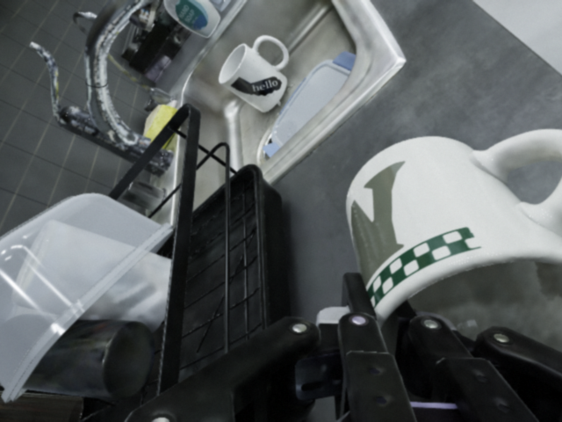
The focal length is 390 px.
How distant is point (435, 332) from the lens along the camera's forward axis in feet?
0.370

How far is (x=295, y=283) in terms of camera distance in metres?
0.326

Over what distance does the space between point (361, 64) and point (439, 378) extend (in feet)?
1.111

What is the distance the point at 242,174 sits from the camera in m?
0.377

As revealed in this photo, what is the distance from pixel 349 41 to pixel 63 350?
0.597 metres

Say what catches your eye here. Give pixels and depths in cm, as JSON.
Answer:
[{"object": "faucet spout", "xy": [140, 18], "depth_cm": 51.6}, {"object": "white mug", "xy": [529, 276], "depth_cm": 16.6}, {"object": "black dish rack", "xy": [185, 204], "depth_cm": 24.9}, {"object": "translucent plastic container", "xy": [43, 262], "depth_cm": 29.9}]

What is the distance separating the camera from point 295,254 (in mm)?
341

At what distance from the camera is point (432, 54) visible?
311mm

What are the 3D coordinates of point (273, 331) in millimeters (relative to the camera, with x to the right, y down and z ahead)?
(-2, 34, 110)

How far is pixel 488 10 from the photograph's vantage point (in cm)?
143.0

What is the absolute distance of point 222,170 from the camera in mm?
769

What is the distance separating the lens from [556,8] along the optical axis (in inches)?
48.29

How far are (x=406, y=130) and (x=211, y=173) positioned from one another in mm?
497

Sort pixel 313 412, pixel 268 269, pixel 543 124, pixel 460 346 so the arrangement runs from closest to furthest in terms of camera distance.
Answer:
pixel 460 346 < pixel 543 124 < pixel 313 412 < pixel 268 269

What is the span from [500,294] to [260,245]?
16.7 cm

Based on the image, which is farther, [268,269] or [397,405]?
[268,269]

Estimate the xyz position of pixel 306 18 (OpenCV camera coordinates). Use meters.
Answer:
(0.052, -0.389, 0.787)

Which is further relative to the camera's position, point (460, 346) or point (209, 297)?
point (209, 297)
